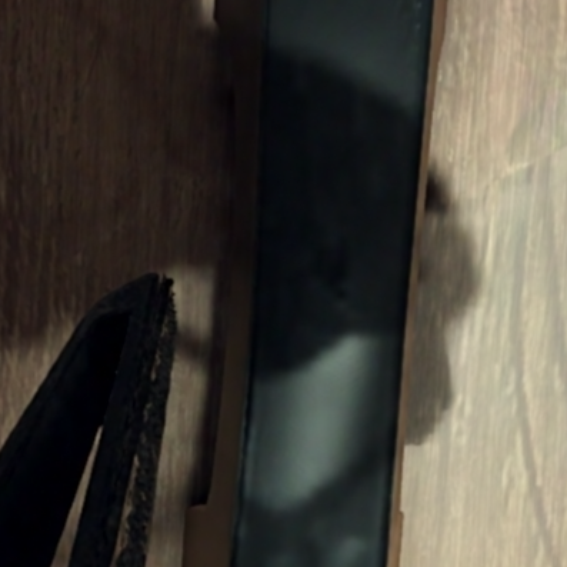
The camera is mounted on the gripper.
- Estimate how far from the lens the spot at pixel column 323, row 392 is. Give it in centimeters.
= 16.7
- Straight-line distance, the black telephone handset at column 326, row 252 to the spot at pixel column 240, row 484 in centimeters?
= 4.3
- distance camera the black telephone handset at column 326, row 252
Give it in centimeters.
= 16.3
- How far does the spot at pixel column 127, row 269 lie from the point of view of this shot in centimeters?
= 20.0
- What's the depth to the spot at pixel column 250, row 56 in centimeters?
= 16.6
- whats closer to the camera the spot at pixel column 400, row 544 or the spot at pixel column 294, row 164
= spot at pixel column 294, row 164
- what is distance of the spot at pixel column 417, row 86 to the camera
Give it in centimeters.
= 16.2
